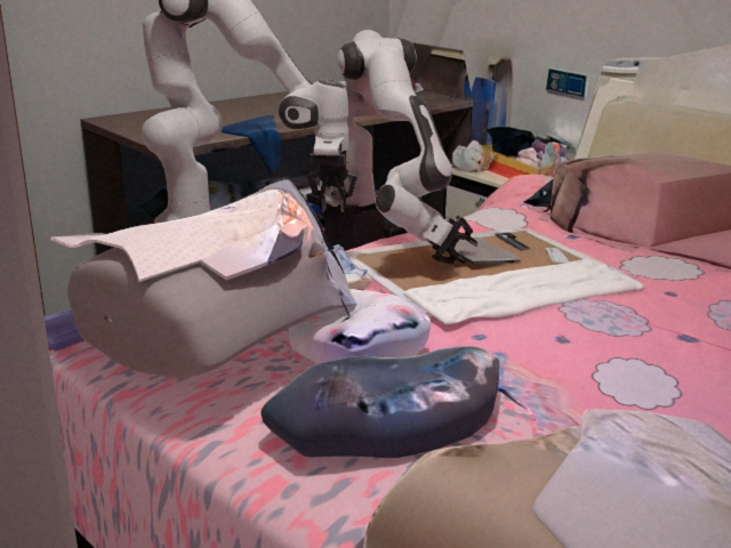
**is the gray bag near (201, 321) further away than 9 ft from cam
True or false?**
False

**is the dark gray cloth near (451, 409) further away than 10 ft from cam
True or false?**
False

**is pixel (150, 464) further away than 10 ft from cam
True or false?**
False

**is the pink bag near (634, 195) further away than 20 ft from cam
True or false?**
False

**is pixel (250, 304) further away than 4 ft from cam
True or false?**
True

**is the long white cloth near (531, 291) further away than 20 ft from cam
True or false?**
False

